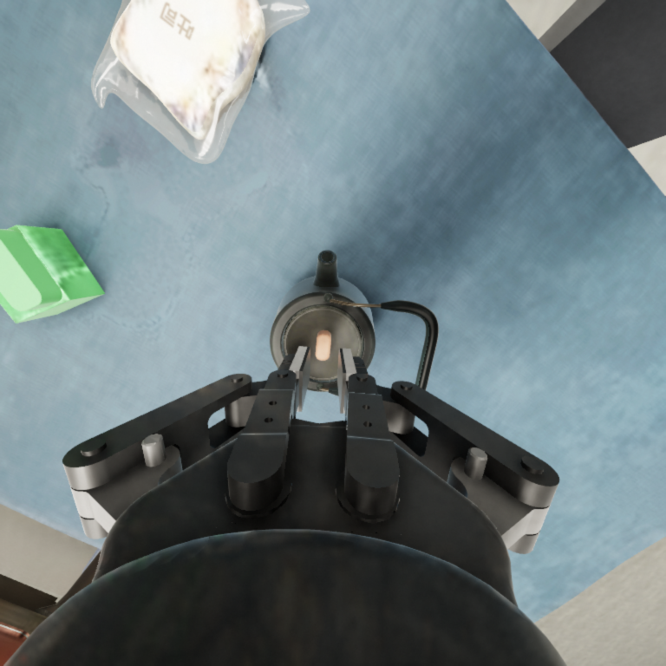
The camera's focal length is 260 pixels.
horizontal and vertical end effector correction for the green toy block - 8.6 inches left; 1.9 inches up
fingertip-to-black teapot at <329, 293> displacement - 0.1 inches right; 1.5 inches up; 1.5 inches forward
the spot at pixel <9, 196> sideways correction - 10.7 inches left
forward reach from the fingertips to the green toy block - 2.4 inches
